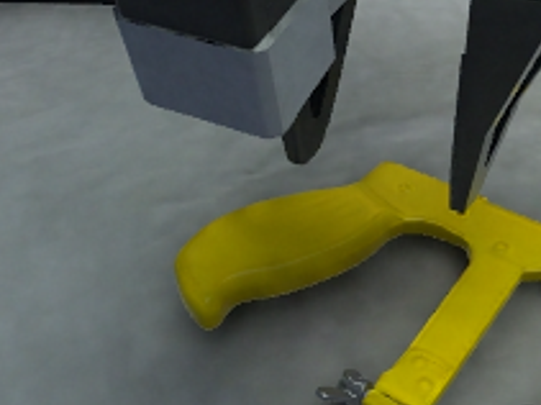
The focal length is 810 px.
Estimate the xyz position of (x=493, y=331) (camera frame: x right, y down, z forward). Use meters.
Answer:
(0.083, 0.048, 0.296)

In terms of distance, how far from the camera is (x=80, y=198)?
37.5 cm

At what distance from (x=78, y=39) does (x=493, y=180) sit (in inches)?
9.92

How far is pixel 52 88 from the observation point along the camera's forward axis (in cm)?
44.0

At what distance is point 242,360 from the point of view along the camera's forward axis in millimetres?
302

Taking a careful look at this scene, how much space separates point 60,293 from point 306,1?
0.221 m

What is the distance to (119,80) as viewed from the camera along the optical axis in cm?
43.9

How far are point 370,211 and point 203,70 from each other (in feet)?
0.609

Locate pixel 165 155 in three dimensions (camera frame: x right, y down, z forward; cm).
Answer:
(-4.8, -2.3, 39.1)

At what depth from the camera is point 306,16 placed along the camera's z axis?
147 mm

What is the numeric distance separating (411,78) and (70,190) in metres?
0.176

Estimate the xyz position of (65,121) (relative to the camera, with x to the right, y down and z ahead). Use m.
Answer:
(-0.100, -0.040, 0.418)

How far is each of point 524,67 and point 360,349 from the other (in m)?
0.140

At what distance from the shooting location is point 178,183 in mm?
376

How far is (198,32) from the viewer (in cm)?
14.1

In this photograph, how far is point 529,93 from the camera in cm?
39.7

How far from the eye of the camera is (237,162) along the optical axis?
0.382 m
